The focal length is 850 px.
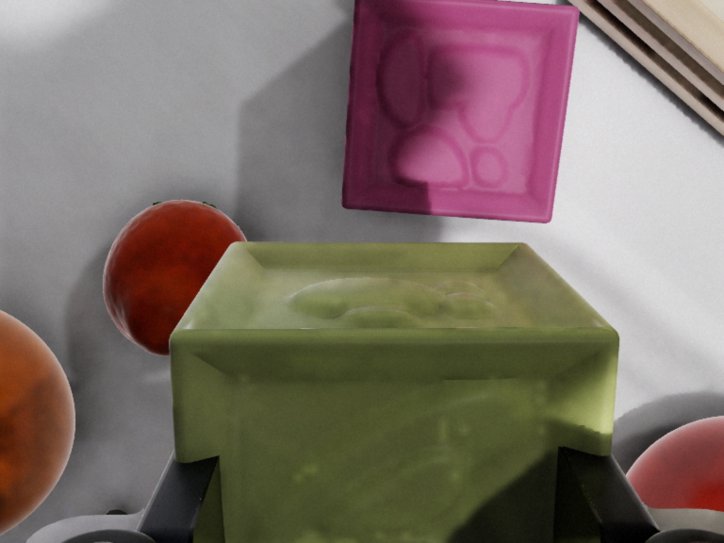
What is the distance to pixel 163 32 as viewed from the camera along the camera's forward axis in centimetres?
25.7

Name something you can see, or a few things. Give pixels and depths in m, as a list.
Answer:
- light green cube (465, 340): 0.101 m
- pink cube (453, 70): 0.210 m

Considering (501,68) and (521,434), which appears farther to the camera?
(501,68)

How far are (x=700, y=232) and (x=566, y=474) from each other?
0.19 metres

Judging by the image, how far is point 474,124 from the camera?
21.3cm

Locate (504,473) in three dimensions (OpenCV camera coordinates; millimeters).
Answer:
(18, 26, 109)

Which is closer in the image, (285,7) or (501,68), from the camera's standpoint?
(501,68)

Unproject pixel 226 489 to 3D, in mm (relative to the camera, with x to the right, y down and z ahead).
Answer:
(-17, 28, 107)

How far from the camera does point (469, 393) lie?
10.5 centimetres

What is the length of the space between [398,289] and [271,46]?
155 millimetres

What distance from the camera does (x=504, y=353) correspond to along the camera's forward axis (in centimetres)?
10.2

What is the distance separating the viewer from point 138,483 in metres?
0.29

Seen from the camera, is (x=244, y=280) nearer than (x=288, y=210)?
Yes

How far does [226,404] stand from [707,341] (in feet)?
0.72

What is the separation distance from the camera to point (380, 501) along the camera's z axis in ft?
0.35

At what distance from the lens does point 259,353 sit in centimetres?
10.1

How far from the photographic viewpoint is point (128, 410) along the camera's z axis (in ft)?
0.93
